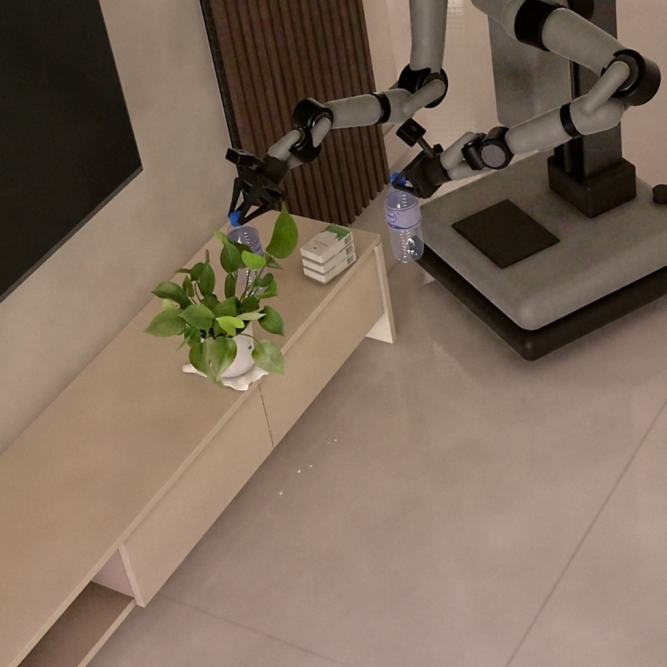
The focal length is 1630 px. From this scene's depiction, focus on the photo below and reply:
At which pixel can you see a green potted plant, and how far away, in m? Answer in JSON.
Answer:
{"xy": [230, 318], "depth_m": 2.894}

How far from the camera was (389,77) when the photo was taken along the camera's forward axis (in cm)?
399.4

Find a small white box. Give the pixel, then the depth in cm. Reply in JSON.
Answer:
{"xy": [318, 278], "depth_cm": 329.1}

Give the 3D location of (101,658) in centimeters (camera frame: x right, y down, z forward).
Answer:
(-42.8, 59.9, 299.9)

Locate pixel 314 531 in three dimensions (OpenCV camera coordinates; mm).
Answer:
(-37, 385, 3168)

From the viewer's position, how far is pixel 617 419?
3.28 m

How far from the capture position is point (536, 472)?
3202 mm

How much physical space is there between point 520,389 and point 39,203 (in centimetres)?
112.1

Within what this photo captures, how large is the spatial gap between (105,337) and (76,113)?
55.7cm

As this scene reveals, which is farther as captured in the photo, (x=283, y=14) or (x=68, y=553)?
(x=283, y=14)

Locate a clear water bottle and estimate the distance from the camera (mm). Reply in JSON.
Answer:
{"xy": [410, 240], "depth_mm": 3224}

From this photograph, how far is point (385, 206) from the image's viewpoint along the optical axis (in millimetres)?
3191

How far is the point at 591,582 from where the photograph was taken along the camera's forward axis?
296.7 cm

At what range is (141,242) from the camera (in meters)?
3.27

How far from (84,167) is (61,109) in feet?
0.43

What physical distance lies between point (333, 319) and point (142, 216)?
1.445 feet

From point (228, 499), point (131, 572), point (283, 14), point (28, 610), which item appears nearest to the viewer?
point (28, 610)

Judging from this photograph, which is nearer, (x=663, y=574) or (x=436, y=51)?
(x=663, y=574)

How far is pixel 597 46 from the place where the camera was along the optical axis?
2.85 m

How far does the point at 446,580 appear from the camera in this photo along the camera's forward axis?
9.917ft
